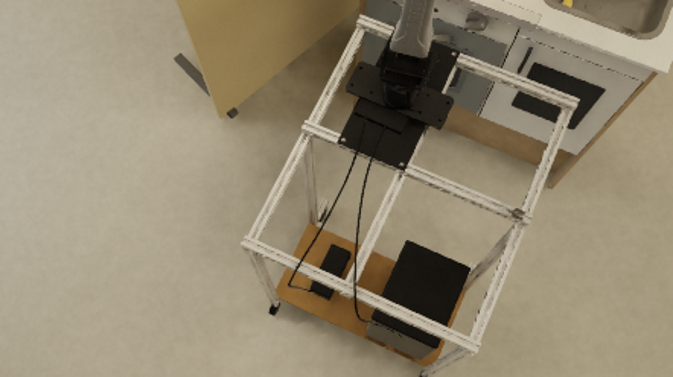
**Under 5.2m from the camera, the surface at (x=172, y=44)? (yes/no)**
yes

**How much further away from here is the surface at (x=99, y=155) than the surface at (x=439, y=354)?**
0.28m

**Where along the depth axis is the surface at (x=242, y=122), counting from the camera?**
2.03m

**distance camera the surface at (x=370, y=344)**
1.80m

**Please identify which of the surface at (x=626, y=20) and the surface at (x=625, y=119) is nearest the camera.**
the surface at (x=626, y=20)

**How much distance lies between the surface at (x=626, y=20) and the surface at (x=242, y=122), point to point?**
1.08m

